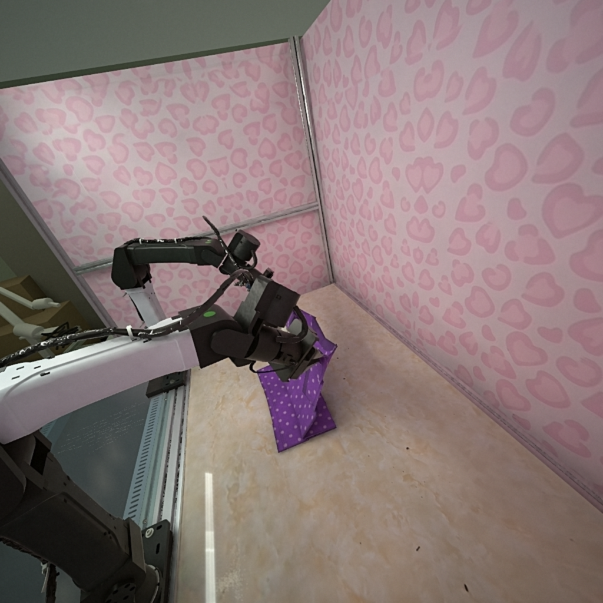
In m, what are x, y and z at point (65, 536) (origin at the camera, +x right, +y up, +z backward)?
(-0.278, -0.277, -0.303)

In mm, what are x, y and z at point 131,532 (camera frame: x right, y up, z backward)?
(-259, -351, -392)

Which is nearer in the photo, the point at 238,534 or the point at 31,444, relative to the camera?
the point at 31,444

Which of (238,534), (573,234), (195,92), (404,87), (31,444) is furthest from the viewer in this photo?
(195,92)

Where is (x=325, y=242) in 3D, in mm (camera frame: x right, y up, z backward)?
(118, 283, -1246)

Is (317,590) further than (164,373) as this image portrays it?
Yes

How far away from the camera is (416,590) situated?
15.40 inches

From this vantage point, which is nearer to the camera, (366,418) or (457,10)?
(457,10)

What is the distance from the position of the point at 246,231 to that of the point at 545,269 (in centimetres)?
100.2

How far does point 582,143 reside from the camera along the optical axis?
338 mm

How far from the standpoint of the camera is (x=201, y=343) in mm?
319

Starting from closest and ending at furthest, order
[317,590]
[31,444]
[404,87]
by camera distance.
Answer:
[31,444] < [317,590] < [404,87]

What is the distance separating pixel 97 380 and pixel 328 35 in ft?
3.448

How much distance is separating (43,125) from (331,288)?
1173 mm

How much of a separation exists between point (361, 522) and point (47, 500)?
47.1cm

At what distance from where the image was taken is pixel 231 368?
914 millimetres

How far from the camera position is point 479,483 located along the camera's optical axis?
0.487m

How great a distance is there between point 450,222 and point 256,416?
0.691 meters

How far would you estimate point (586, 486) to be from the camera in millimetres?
461

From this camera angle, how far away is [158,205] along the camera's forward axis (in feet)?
3.283

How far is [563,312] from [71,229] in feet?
4.601

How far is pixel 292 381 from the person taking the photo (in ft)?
2.505

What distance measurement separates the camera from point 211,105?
0.923 metres
